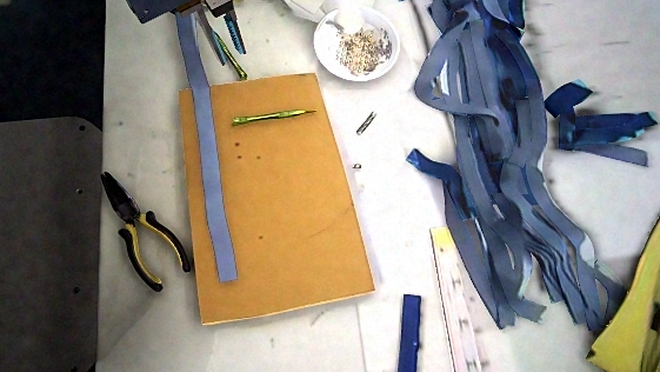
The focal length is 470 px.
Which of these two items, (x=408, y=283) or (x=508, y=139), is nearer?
(x=408, y=283)

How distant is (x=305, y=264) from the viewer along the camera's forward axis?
1.709 ft

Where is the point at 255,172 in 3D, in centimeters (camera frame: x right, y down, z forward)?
(-8.6, -1.6, 55.1)

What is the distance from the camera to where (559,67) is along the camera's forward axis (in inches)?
25.46

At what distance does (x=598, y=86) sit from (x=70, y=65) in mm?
1453

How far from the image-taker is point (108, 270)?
52.4cm

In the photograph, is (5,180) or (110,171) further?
(5,180)

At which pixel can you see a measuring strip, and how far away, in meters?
(444, 264), 0.549 meters

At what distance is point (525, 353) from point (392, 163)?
0.850 feet

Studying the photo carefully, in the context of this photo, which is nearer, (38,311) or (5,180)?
(38,311)

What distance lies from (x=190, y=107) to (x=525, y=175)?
1.367 feet

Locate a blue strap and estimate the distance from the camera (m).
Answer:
(187, 41), 0.597 m

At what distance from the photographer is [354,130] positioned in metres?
0.598

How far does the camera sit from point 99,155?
961 mm

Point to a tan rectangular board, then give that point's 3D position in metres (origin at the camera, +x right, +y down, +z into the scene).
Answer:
(302, 180), at (-0.032, -0.006, 0.551)

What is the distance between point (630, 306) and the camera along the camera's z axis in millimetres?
536

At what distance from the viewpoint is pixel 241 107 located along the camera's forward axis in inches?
22.66

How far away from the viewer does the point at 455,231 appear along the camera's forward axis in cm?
56.1

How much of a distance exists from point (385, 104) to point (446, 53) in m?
0.111

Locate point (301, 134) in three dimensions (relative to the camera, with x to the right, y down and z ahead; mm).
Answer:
(-34, -61, 569)
